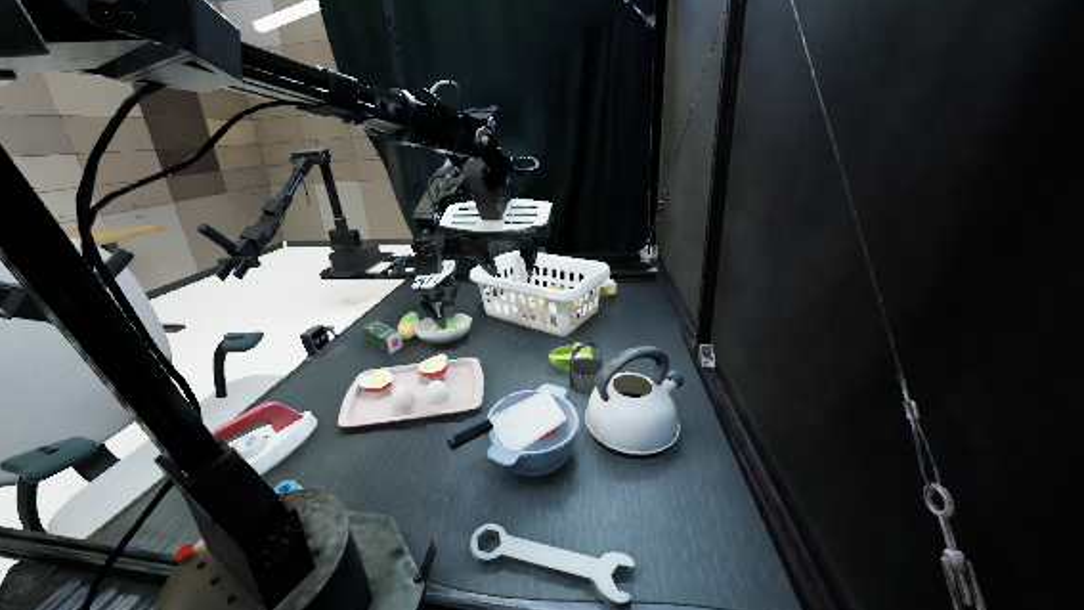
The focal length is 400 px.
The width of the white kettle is eleven centimetres.
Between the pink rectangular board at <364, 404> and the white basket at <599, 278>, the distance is forty-nine centimetres.
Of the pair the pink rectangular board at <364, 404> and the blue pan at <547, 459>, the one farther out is the pink rectangular board.
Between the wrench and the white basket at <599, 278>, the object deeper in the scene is the white basket.
